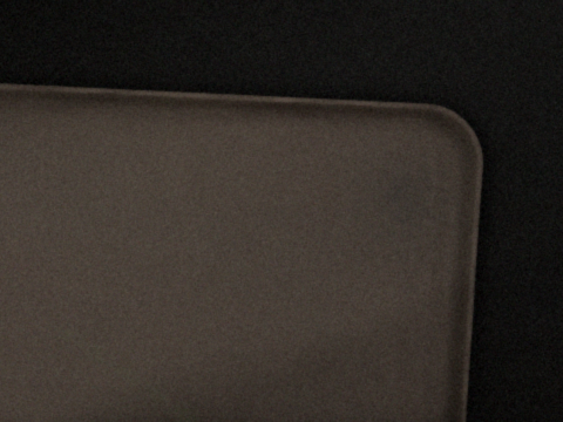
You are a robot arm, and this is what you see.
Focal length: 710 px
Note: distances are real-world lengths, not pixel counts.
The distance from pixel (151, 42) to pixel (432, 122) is 0.170 m.
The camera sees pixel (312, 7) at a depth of 0.411 m.
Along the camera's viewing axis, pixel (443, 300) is 0.423 m out.
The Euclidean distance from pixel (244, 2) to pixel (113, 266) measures 0.173 m.
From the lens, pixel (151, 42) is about 0.410 m away.
